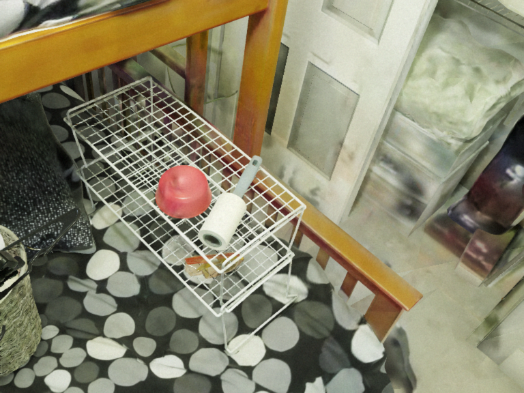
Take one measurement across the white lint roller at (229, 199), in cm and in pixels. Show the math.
Real span ~ 5.9 cm
Edge pixels: (220, 194), (246, 208)
Span in the image = sqrt((246 - 220)**2 + (208 - 194)**2) = 30 px
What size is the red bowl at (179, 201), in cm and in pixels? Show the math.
Real span ~ 11.5 cm
Edge pixels: (155, 192), (211, 192)
Span in the image = 211 - 155 = 56 px
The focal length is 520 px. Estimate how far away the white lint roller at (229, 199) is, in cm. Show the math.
Distance = focal length * real span / span in the image = 520 * 5.9 / 30 = 102.3 cm
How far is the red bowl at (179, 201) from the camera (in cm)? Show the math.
Distance = focal length * real span / span in the image = 520 * 11.5 / 56 = 106.8 cm
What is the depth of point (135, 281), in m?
1.351
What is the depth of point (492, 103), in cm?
202.0
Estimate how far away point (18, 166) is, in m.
1.369
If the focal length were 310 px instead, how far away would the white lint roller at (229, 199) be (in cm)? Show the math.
Distance = focal length * real span / span in the image = 310 * 5.9 / 30 = 61.0 cm
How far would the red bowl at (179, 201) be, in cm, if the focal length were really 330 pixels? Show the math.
Distance = focal length * real span / span in the image = 330 * 11.5 / 56 = 67.8 cm
